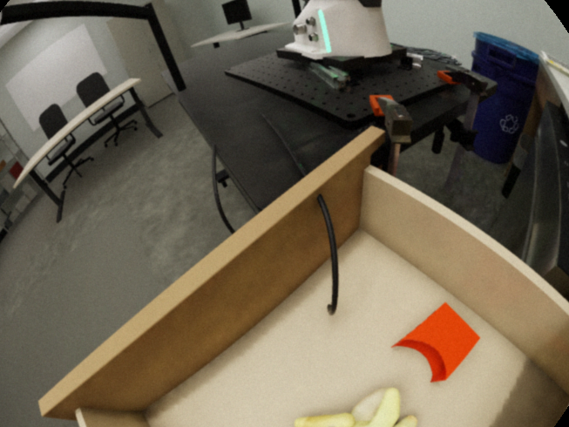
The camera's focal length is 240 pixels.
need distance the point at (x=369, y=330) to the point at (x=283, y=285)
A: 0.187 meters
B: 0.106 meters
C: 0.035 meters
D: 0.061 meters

B

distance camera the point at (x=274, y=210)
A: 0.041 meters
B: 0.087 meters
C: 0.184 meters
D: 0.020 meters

C

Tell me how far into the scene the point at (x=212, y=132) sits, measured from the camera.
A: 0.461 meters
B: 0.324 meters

B

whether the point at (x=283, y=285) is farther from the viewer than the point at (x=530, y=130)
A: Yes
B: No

B

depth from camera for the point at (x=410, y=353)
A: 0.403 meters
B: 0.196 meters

B

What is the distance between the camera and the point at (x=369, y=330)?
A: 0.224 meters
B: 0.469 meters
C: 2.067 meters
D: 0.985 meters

A

